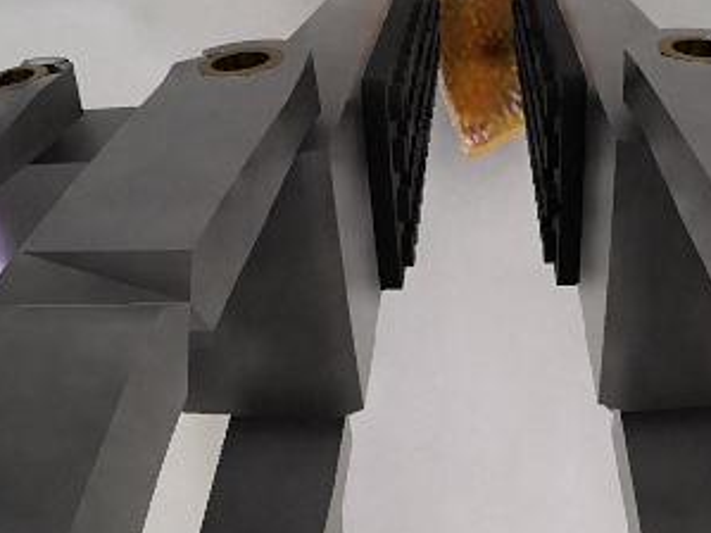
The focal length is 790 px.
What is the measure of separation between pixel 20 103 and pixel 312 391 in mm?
29

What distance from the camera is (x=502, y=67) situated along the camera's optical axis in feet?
0.406

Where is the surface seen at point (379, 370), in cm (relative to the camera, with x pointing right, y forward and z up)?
(0.4, 14.1, -1.8)

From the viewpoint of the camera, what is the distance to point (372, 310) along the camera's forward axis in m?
0.066

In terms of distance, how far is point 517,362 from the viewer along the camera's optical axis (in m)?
0.139

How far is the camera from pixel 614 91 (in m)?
0.053

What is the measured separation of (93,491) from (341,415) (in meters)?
0.040

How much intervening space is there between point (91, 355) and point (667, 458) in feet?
0.140

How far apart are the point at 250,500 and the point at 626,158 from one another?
0.035m

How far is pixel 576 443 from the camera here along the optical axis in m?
0.136

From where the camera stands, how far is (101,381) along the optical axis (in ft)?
0.080

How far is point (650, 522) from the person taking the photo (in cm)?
4.8

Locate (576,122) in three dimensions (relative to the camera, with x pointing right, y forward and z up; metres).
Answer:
(0.017, 0.060, 0.011)

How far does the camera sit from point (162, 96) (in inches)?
1.83

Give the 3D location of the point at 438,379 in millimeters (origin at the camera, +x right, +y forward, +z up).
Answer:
(15, 140, -20)

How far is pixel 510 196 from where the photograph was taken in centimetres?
14.3
